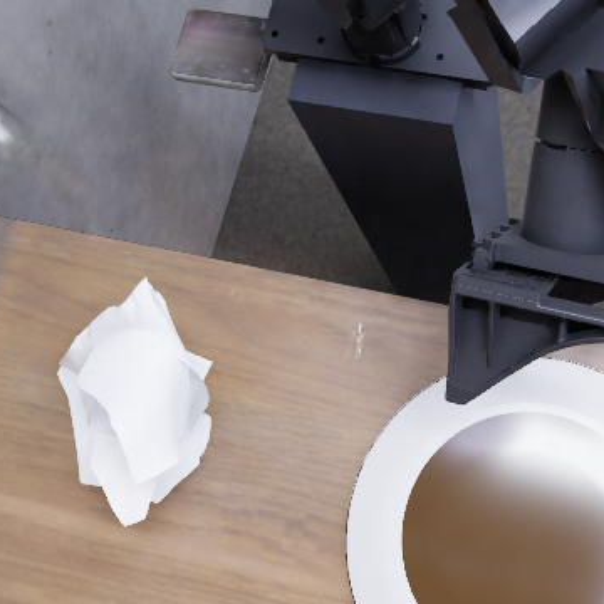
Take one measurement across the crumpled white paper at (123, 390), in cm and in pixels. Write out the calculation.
True size ≈ 12.7 cm
Endpoints: (73, 340), (197, 464)
Size in the image = √((197 − 73)² + (464 − 340)²) = 175 px
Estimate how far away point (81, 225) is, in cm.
123.9
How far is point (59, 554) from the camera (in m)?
0.67
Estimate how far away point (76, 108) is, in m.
1.18
